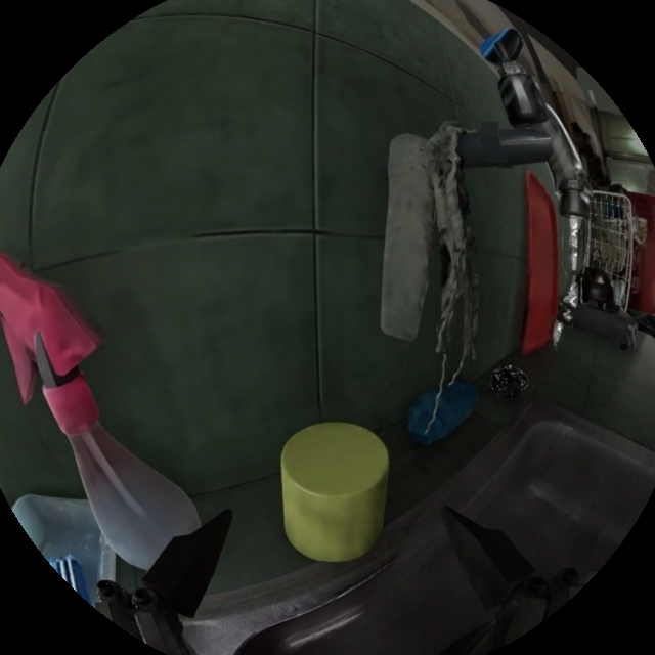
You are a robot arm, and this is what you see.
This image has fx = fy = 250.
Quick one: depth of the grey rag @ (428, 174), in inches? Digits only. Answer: 5
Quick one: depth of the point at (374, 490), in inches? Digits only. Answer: 5
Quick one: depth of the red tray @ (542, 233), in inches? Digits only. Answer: 17
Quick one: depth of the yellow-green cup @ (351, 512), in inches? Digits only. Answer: 4
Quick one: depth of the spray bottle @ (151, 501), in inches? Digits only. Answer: 4
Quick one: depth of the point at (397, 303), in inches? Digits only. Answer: 6
